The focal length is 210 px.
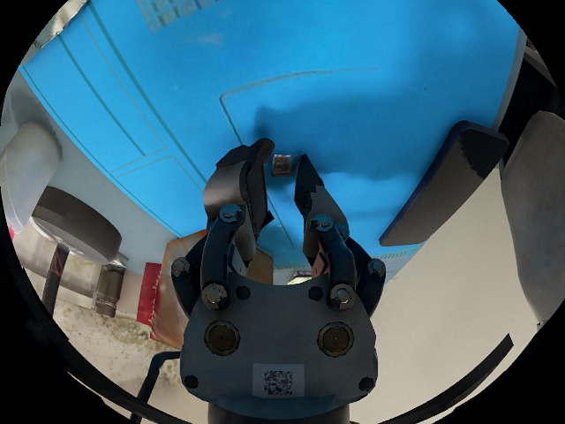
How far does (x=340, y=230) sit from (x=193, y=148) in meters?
0.099

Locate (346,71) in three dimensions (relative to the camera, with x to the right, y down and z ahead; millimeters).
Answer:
(30, -65, 79)

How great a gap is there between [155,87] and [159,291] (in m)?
0.220

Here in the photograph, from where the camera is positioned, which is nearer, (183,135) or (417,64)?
(417,64)

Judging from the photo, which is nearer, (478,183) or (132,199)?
(478,183)

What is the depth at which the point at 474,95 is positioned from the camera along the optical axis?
7.2cm

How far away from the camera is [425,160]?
4.81 inches

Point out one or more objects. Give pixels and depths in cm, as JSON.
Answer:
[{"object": "tiny rectangular component", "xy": [284, 170], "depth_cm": 13.2}, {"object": "black smartphone", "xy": [467, 171], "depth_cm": 11.5}, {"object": "brown bottle", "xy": [104, 287], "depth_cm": 29.1}]

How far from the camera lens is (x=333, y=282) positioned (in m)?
0.067

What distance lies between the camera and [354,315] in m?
0.064

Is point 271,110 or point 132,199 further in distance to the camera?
point 132,199

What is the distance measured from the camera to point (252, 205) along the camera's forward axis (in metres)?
0.104

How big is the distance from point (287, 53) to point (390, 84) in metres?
0.053

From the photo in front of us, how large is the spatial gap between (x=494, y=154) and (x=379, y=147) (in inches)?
4.10

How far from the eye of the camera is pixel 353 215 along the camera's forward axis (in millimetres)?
184

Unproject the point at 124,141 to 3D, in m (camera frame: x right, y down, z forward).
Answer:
(-0.107, -0.048, 0.107)

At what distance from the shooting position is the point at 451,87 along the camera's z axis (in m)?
0.073

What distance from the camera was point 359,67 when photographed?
0.249 ft
